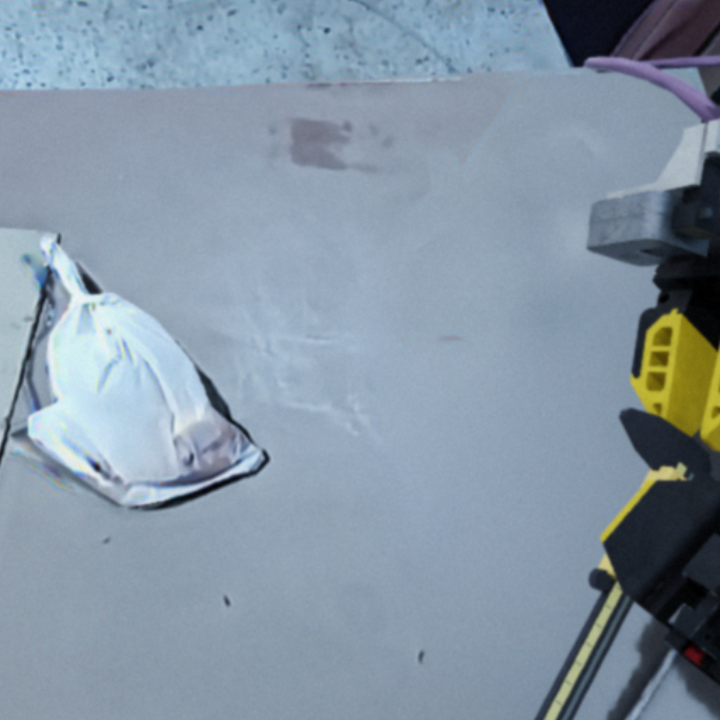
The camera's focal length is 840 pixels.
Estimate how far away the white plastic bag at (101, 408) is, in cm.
52.5
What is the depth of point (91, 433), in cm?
50.4
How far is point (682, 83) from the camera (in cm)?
39.2
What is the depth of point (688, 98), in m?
0.39
